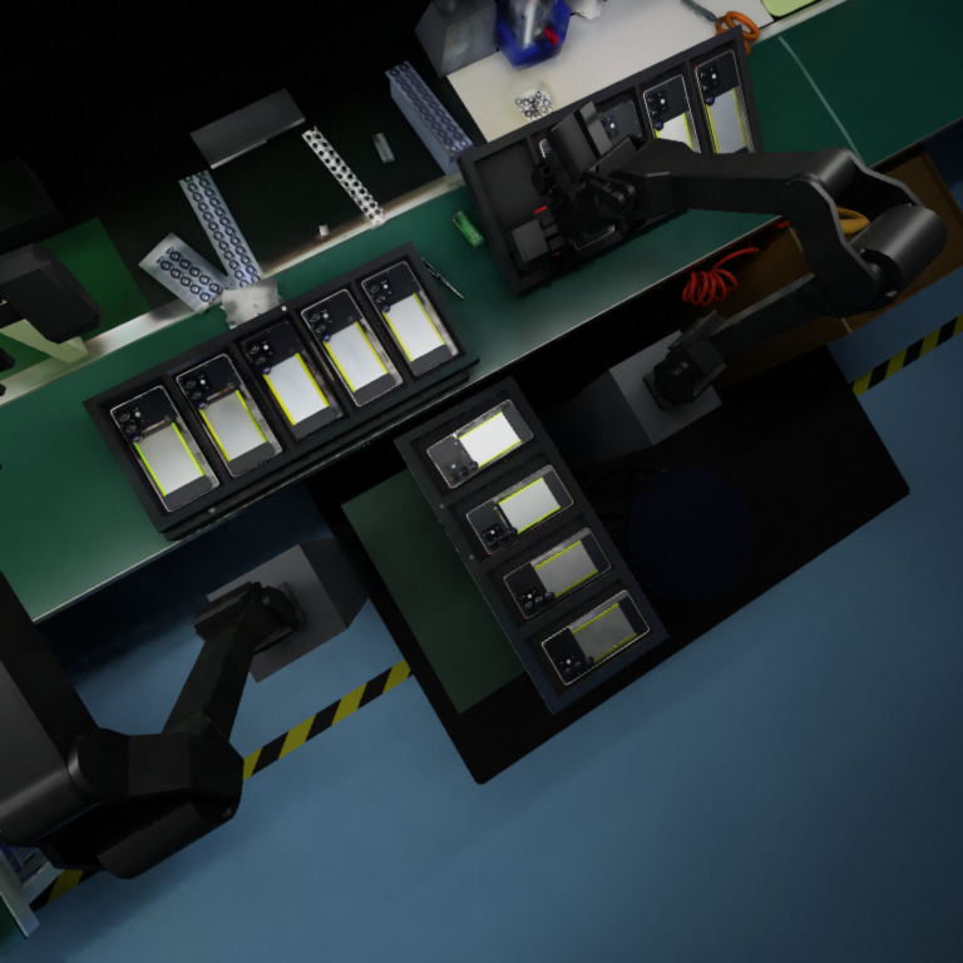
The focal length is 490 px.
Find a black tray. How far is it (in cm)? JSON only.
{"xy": [121, 393], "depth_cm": 67.3}
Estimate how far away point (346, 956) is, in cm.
131.6
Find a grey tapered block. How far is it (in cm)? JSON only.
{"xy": [463, 21], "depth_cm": 74.5}
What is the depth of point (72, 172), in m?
0.737
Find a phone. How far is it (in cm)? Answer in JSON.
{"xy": [415, 311], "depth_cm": 73.9}
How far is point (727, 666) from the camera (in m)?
1.510
